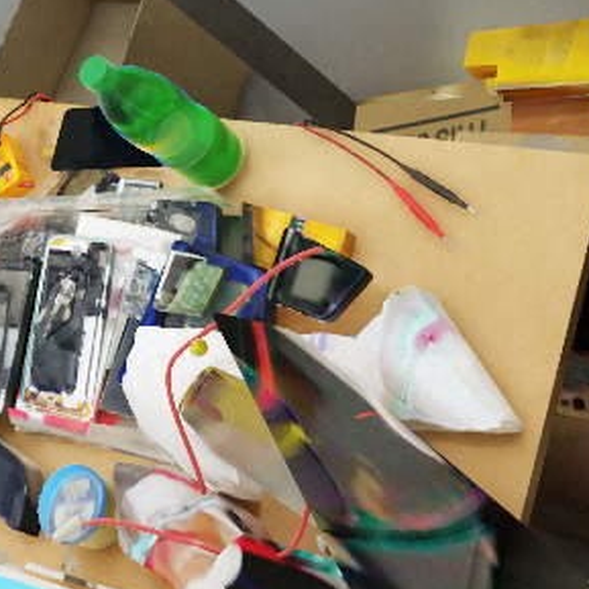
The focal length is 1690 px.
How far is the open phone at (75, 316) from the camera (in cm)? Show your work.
Real size ≈ 17.4 cm
Edge pixels: (57, 415), (90, 238)
Apparent size = √((90 - 57)² + (415 - 238)²) = 180 px
Distance from the camera = focal length · real size / apparent size = 1690 · 17.4 / 180 = 163.4 cm
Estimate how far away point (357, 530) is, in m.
1.303
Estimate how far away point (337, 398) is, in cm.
133.5
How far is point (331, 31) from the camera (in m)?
2.596
